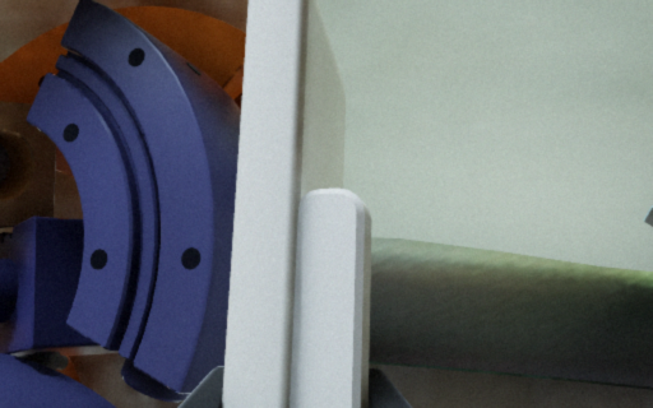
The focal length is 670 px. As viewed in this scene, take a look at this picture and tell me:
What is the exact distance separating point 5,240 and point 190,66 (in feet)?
0.232

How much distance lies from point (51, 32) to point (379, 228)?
0.684ft

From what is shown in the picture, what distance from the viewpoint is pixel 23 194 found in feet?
0.600

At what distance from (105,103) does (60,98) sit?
12 mm

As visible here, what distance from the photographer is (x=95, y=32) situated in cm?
15.7

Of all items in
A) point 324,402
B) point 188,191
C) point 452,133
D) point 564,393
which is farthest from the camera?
point 452,133

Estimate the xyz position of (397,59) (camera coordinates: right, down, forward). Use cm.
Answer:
(4.1, -8.3, 38.8)

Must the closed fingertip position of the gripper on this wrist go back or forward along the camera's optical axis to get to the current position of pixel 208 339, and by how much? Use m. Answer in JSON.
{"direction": "forward", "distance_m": 0.020}

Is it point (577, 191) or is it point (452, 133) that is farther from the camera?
point (452, 133)

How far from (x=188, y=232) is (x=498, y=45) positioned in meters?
0.284

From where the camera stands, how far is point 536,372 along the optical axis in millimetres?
240

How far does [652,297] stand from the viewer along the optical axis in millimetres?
264

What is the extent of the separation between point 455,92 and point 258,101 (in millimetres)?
289

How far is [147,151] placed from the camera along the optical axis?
147 mm

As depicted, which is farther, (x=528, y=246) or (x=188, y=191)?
(x=528, y=246)

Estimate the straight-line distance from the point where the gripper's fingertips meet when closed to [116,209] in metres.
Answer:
0.060

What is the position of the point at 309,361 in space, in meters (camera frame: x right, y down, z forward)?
(-0.002, 0.022, 0.093)

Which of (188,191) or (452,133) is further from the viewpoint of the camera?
(452,133)

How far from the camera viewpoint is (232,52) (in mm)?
187

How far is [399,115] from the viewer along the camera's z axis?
0.380 m

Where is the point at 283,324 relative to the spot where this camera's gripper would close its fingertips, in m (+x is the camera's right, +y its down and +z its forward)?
(-0.001, -0.016, -0.020)

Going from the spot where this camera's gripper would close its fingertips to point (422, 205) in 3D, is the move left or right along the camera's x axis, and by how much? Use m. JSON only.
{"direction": "right", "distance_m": 0.057}

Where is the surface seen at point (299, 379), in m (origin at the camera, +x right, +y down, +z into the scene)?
(-0.004, 0.024, 0.093)

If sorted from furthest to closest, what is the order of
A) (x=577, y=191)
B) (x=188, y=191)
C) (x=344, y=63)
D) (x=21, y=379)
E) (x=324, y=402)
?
(x=344, y=63), (x=577, y=191), (x=21, y=379), (x=188, y=191), (x=324, y=402)

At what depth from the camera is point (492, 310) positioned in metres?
0.262

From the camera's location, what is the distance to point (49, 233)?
0.171m
